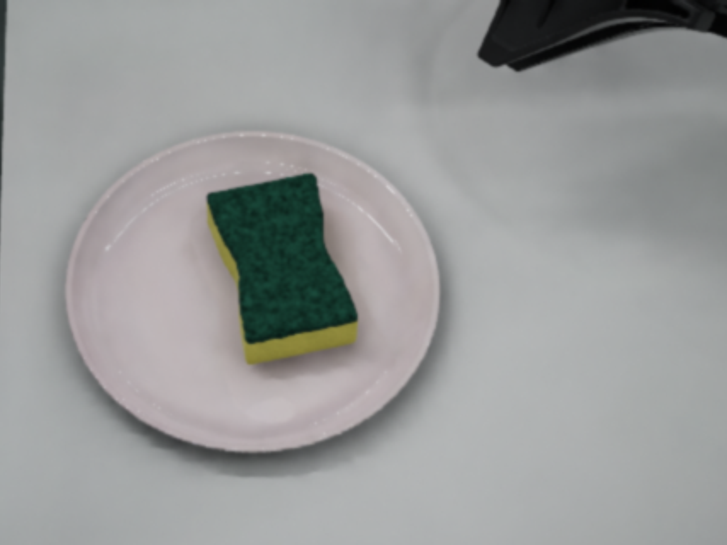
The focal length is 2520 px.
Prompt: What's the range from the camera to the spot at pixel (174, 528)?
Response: about 120 cm

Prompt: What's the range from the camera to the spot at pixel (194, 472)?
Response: about 122 cm

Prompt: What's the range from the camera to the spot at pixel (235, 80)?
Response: about 134 cm

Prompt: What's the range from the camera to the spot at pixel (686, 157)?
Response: about 133 cm

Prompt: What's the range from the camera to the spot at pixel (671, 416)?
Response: about 124 cm

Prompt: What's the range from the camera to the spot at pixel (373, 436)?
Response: about 126 cm

